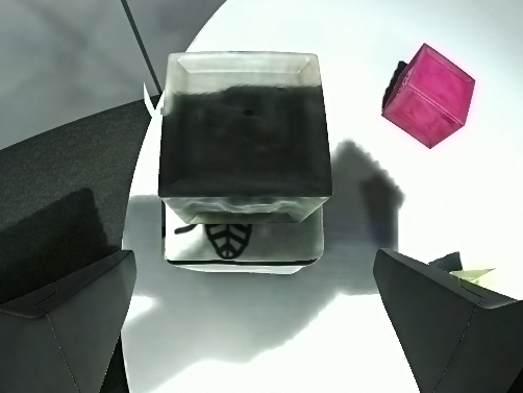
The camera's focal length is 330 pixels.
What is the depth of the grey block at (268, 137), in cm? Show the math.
Physical size: about 5.4 cm
Edges: (160, 137), (327, 137)
Size in pixels = 327 - 160 = 167 px
Depth = focal length * physical size / size in pixels = 330 * 5.4 / 167 = 10.7 cm
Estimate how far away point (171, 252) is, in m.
0.149
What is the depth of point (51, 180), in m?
1.016
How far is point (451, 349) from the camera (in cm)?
6.6
